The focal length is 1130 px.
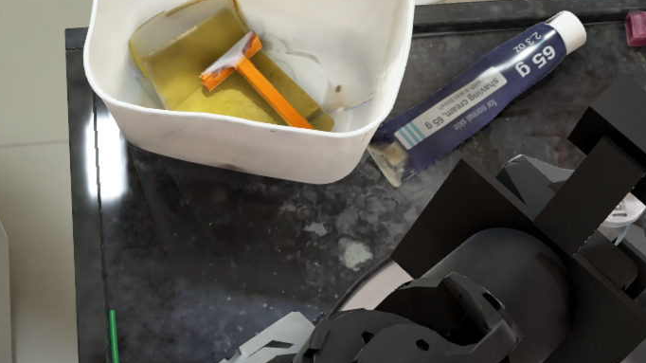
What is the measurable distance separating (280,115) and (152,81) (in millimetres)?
83

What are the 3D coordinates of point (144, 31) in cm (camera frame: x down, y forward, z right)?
(-9.7, 73.4, -11.6)

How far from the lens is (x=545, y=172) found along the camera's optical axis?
49.0 cm

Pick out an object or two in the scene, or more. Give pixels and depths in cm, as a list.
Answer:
- blue shaving cream tube (516,72): 74.8 cm
- green cord (114,355): 65.5 cm
- orange razor (268,88): 71.2 cm

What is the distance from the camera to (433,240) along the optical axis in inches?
19.24

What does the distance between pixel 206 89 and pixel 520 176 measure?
0.297m

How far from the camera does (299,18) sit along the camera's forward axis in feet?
2.385

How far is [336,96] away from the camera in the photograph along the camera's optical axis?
73.4 centimetres

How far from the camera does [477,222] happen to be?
47.2 cm

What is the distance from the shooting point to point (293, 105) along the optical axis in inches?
28.50

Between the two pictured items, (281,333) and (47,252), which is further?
(47,252)

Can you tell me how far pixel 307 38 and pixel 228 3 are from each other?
0.057 m

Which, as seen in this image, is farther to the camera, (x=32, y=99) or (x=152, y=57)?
(x=32, y=99)

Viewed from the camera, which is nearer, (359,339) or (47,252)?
(359,339)

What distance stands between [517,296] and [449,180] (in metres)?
0.067

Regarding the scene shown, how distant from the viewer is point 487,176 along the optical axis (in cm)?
46.5

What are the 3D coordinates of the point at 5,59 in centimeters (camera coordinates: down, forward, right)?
(-18.9, 175.0, -49.2)

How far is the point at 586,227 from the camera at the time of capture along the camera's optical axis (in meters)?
0.426
